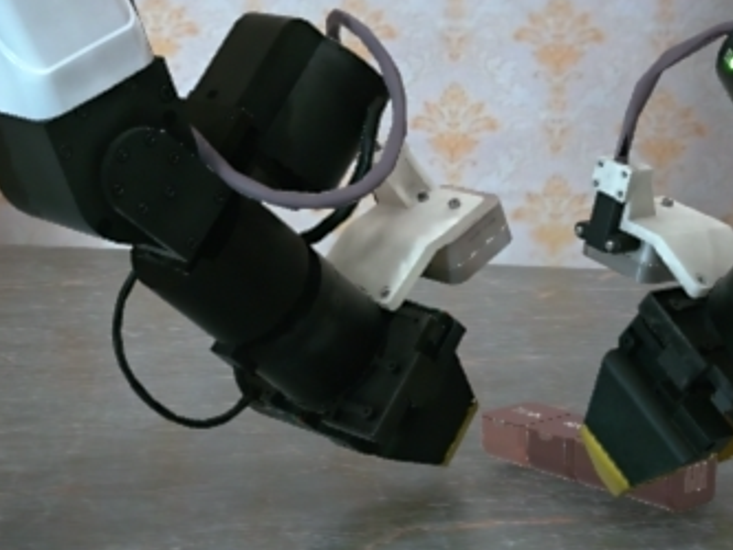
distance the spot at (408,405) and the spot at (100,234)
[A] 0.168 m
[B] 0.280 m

A

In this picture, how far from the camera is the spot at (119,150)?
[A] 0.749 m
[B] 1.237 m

A

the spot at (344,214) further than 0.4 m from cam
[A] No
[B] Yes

B

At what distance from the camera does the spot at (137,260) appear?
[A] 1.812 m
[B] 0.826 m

B

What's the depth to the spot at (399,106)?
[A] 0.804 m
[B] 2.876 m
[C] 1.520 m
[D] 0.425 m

A

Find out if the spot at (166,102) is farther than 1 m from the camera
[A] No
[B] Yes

A

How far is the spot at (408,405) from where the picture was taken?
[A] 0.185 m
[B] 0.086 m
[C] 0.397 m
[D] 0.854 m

D

